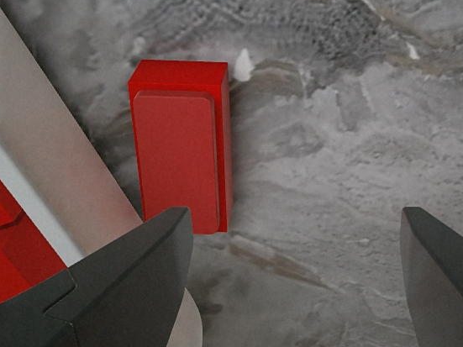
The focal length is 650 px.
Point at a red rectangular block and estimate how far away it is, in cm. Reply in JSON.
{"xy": [168, 171], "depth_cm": 23.1}
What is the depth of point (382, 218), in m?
0.270
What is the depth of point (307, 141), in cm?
25.2
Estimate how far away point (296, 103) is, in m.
0.244
